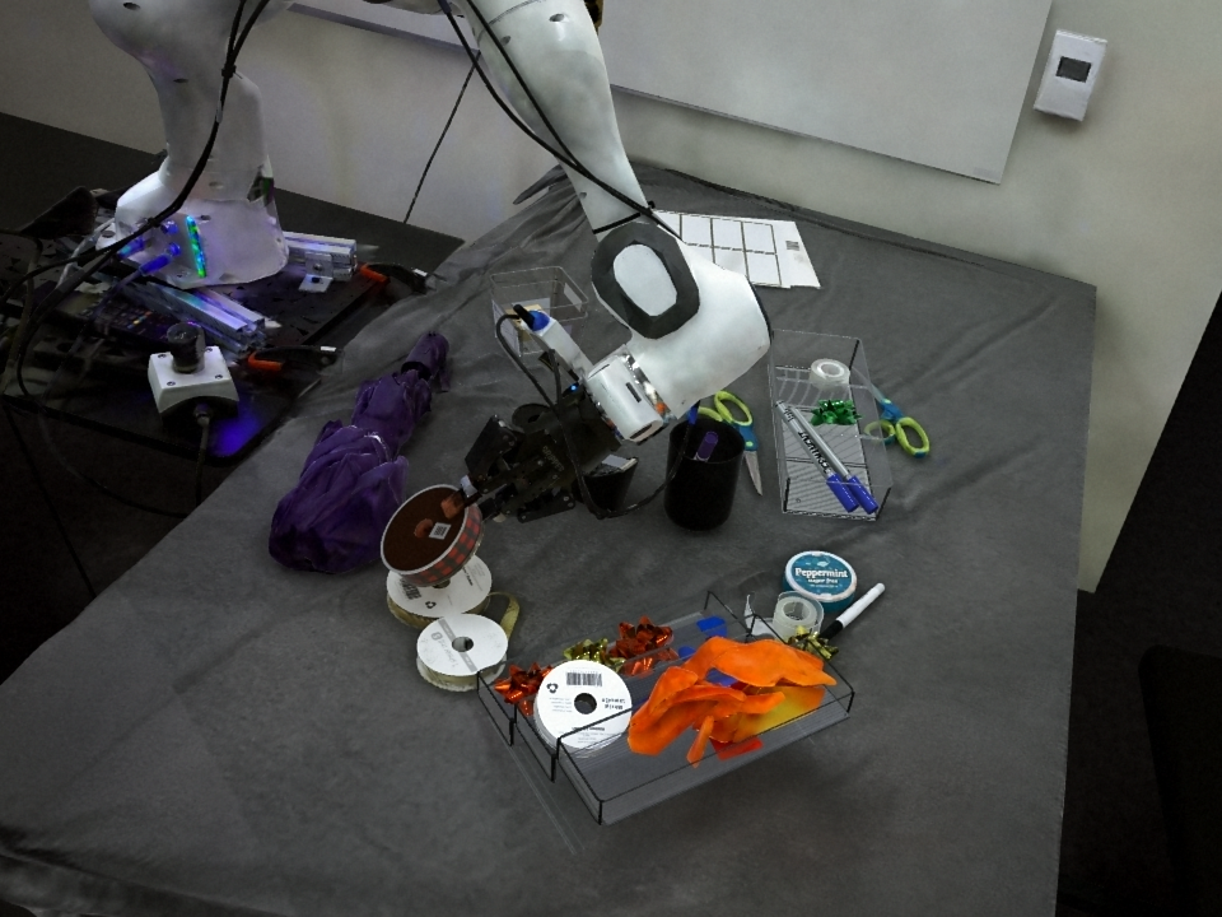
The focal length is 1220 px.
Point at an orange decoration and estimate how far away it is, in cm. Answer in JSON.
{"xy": [780, 699], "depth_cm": 99.1}
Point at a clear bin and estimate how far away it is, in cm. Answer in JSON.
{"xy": [563, 298], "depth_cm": 160.0}
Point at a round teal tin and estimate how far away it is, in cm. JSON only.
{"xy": [807, 571], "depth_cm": 131.3}
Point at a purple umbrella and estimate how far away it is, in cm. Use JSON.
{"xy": [345, 512], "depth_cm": 119.8}
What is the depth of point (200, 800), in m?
0.992
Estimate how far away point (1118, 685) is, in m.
2.330
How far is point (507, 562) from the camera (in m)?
1.276
